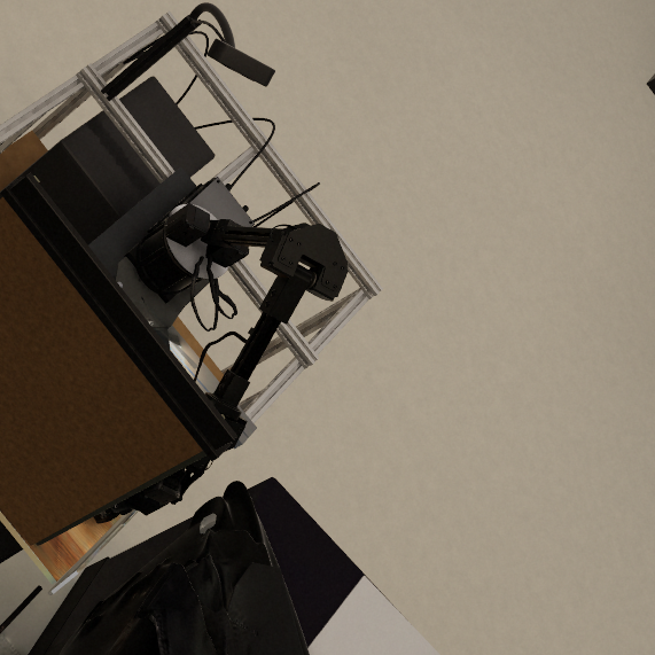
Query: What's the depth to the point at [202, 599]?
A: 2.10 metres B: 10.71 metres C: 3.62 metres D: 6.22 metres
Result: A
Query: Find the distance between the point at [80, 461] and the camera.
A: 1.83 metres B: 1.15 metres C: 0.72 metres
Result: A
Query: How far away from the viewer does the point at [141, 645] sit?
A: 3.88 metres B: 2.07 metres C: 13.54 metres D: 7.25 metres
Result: B
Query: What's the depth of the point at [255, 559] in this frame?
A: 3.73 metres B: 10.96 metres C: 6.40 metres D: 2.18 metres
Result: D
